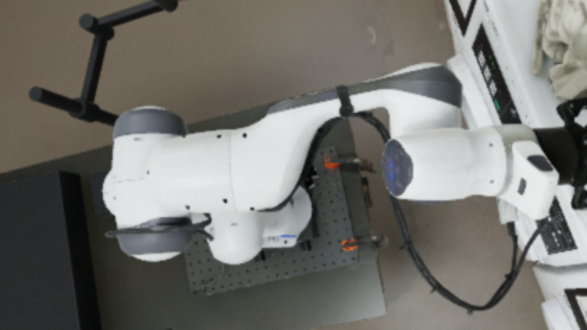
<question>What's the distance to pixel x=141, y=153 from the camera position? Report lengths in feet. Answer in a sentence.</question>
<answer>Its depth is about 2.8 ft.</answer>
<question>For this image, determine the depth of pixel x=277, y=216. Report lengths in feet. Answer in a sentence.</question>
<answer>I'd estimate 4.4 ft.</answer>
<question>Can you tell me whether pixel x=116, y=20 or pixel x=479, y=249 is closer to the camera? Answer in a sentence.</question>
<answer>Pixel x=116, y=20 is closer to the camera.</answer>
